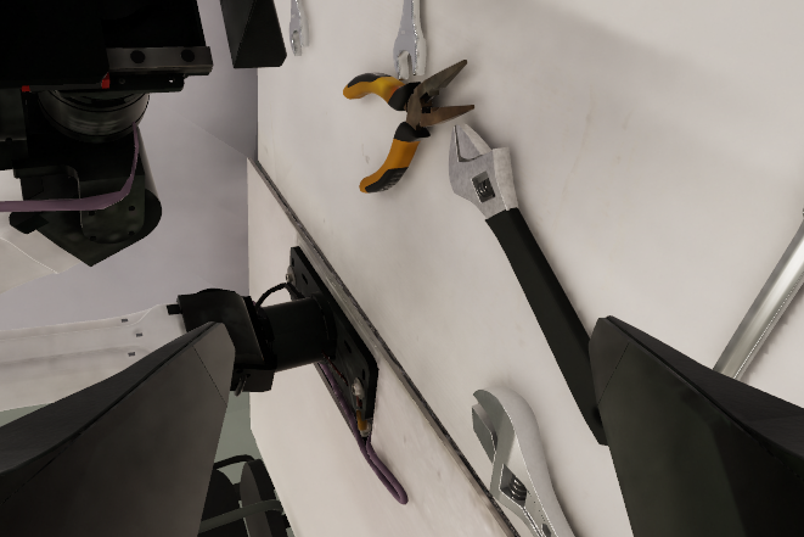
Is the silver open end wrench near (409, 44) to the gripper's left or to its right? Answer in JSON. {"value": "right"}
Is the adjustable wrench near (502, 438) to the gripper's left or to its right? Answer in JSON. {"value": "right"}
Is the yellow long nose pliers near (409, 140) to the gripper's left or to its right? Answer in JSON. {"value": "right"}
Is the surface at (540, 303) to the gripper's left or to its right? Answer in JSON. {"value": "right"}
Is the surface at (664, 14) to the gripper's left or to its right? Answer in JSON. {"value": "right"}
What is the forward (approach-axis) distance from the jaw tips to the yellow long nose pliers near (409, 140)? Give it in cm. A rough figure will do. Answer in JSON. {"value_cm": 26}
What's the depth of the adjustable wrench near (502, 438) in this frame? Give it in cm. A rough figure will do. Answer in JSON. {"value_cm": 40}
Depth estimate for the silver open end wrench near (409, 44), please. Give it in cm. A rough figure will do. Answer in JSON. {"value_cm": 44}
